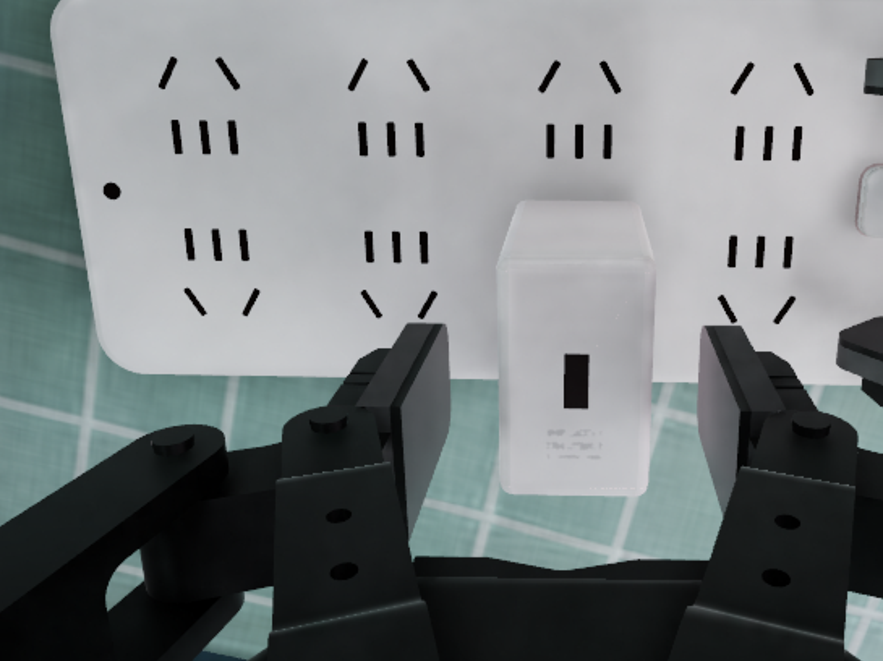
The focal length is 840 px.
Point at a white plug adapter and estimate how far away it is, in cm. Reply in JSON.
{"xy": [579, 324], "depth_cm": 14.9}
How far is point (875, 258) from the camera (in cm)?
19.4
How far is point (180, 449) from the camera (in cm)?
10.5
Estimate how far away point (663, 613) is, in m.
0.08
